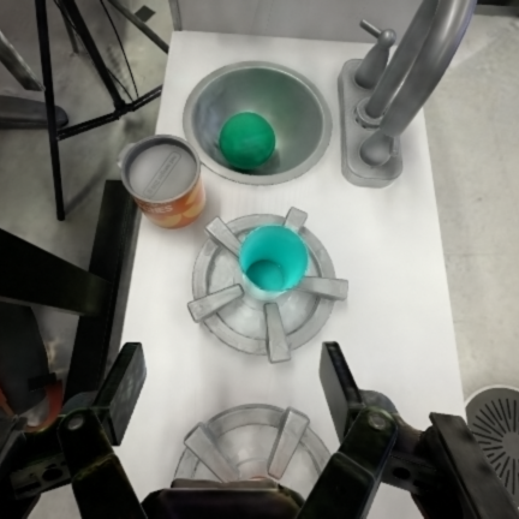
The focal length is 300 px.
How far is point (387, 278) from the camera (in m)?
0.289
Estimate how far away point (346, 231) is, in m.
0.302
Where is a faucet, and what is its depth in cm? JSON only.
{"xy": [436, 22], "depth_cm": 17.4}
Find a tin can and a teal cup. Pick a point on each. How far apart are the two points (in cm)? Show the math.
Tin can: pixel (176, 213), depth ≈ 26.4 cm
Teal cup: pixel (284, 262), depth ≈ 26.0 cm
Difference across the image ≈ 10.3 cm
Depth difference = 26.4 - 26.0 = 0.4 cm
Distance = sqrt(difference across the image^2 + depth difference^2) = sqrt(10.3^2 + 0.4^2) = 10.3 cm
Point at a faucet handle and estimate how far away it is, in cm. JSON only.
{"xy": [376, 153], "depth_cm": 29.0}
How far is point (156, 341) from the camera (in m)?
0.266
